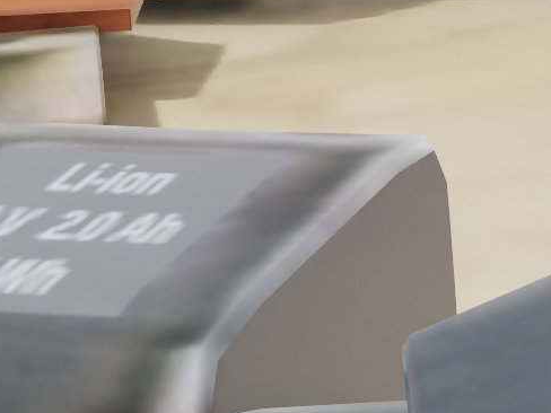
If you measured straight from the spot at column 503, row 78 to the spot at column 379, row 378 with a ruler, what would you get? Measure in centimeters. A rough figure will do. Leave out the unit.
17
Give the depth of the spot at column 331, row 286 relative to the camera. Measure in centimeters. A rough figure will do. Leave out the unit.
45
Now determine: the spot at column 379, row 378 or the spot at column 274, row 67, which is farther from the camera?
spot at column 274, row 67
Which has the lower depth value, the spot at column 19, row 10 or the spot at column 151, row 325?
spot at column 151, row 325
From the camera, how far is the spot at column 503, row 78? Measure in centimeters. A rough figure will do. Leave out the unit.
62
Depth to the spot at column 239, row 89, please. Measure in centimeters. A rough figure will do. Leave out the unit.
63
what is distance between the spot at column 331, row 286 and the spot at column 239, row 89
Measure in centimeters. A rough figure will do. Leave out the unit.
18
